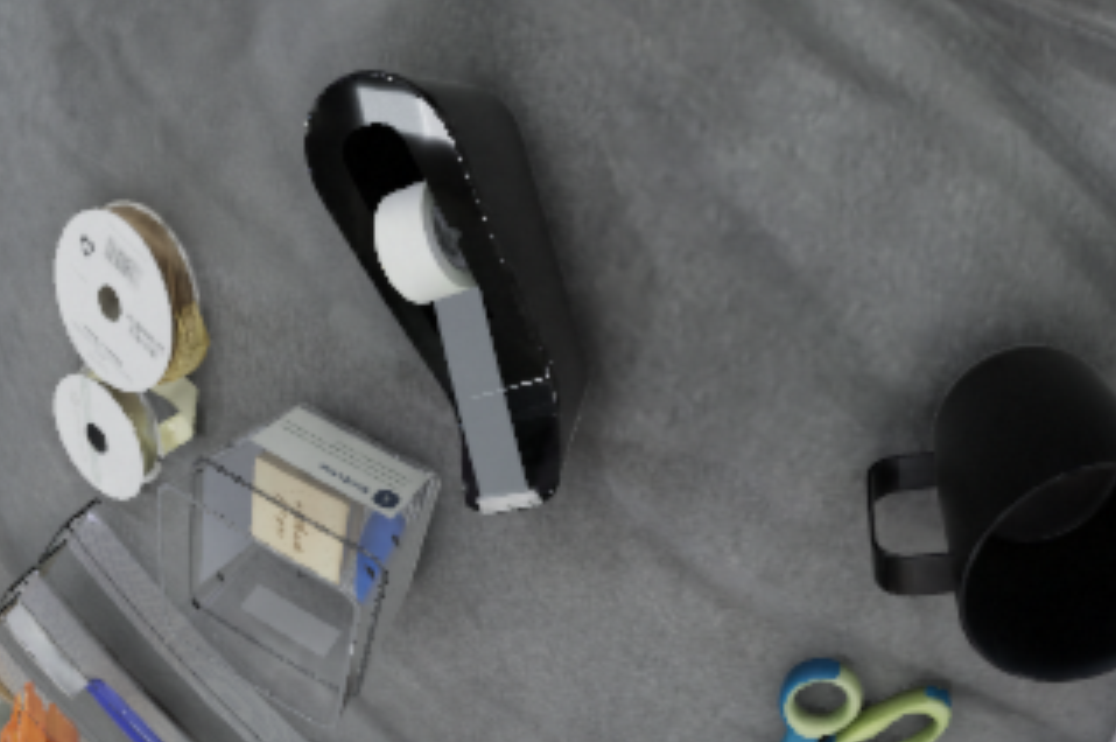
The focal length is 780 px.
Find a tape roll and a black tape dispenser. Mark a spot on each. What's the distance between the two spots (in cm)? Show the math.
Tape roll: at (432, 260), depth ≈ 23.9 cm
Black tape dispenser: at (477, 152), depth ≈ 24.0 cm
Offset across the image ≈ 3.8 cm
Depth offset = 24.0 - 23.9 = 0.1 cm
Straight-line distance = √(offset across the image² + depth offset²) = √(3.8² + 0.1²) = 3.8 cm
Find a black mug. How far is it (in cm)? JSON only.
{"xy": [1051, 530], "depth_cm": 27.3}
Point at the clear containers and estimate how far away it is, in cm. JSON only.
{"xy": [148, 645], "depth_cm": 46.8}
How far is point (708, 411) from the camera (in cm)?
31.6
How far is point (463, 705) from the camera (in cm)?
42.7
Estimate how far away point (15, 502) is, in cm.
46.2
